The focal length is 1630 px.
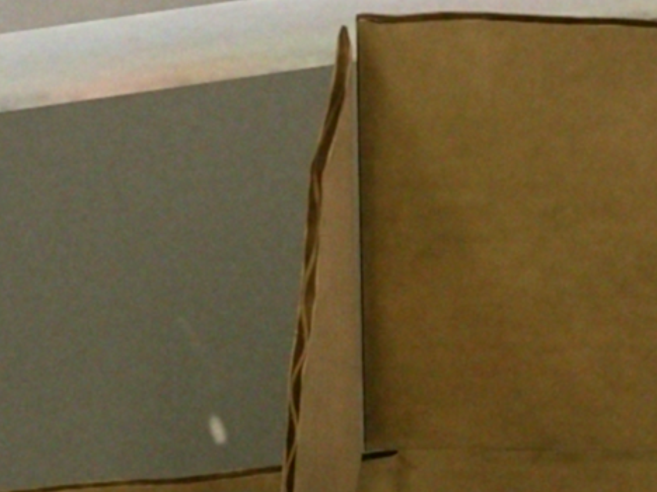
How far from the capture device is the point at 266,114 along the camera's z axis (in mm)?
498

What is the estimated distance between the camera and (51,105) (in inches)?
19.77

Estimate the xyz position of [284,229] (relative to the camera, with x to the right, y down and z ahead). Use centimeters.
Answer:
(-1.3, -0.5, 47.6)

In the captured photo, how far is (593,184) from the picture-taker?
14.3cm

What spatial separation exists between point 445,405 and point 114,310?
0.30 metres

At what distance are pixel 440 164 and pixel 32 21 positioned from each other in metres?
0.41

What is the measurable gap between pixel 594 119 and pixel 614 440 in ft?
0.16

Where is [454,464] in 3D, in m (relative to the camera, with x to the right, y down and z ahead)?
(0.014, 0.024, 0.176)

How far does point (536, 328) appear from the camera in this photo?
0.16 metres

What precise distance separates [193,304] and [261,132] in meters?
0.06

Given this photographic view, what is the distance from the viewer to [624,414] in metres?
0.17

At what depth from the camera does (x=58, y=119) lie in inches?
19.66

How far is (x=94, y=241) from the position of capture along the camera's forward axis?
1.559 ft

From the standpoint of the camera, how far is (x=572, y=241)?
0.487 feet

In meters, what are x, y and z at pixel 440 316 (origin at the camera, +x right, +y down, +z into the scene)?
(0.011, 0.007, 0.157)

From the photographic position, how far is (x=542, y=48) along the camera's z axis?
5.17 inches
